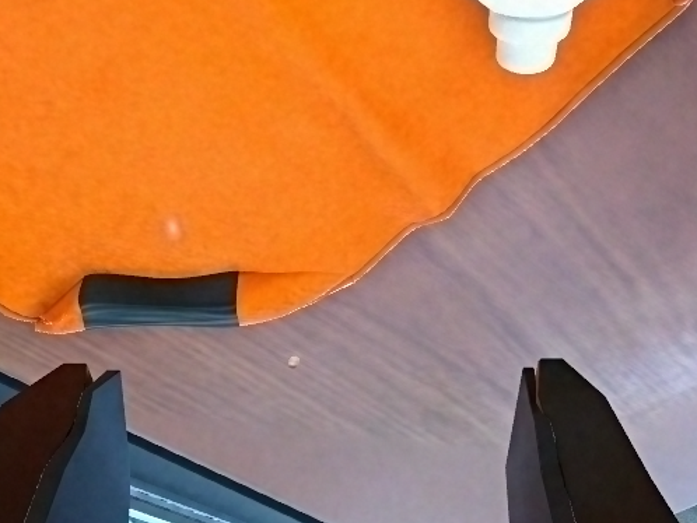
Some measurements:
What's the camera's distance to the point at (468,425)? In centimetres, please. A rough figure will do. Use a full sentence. Seen from the camera, the point at (468,425) lies at a depth of 31cm.
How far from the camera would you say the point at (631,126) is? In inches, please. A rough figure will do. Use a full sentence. The camera sees the point at (631,126) at a depth of 9in.
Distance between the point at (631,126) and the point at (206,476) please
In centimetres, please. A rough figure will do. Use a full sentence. A straight line from the point at (631,126) to the point at (206,476) would be 31cm long.
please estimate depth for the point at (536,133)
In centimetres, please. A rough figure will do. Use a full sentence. Along the camera's viewing axis, the point at (536,133) is 21cm out.
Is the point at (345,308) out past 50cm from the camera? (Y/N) N
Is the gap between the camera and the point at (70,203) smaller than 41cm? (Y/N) Y
